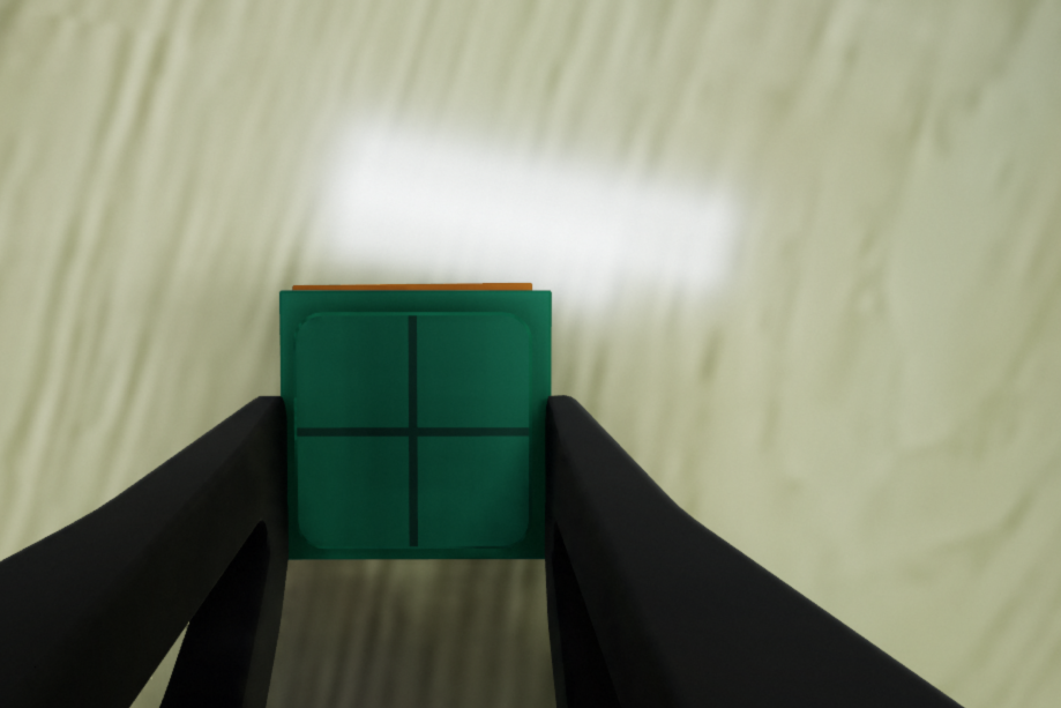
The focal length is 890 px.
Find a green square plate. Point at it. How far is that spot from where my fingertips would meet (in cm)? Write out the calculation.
Where the fingertips would meet: at (417, 437), depth: about 10.6 cm
Green square plate: at (404, 414), depth: about 9.9 cm
Ahead = object depth - fingertip depth = 9.9 - 10.6 = -0.7 cm
Right of the fingertips: about -0.1 cm
Down from the fingertips: about -0.3 cm
Total distance = sqrt(ahead^2 + right^2 + down^2) = sqrt((-0.7)^2 + (-0.1)^2 + (-0.3)^2) = 0.8 cm
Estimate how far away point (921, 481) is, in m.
0.147
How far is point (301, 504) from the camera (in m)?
0.099
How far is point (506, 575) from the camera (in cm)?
14.8
